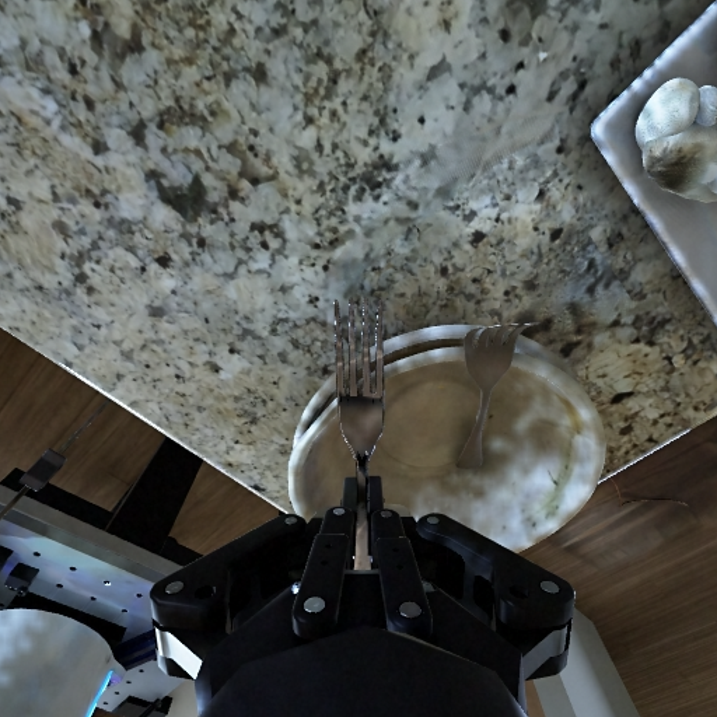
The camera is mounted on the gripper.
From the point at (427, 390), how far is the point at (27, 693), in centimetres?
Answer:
47.4 cm
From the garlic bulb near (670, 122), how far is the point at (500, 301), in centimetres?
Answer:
12.4 cm
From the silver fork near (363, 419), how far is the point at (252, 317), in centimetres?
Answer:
13.4 cm
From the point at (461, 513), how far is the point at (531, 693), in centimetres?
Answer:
163.7 cm
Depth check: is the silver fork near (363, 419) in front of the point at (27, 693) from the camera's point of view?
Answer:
Yes
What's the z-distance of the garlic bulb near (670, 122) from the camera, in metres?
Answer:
0.201 m
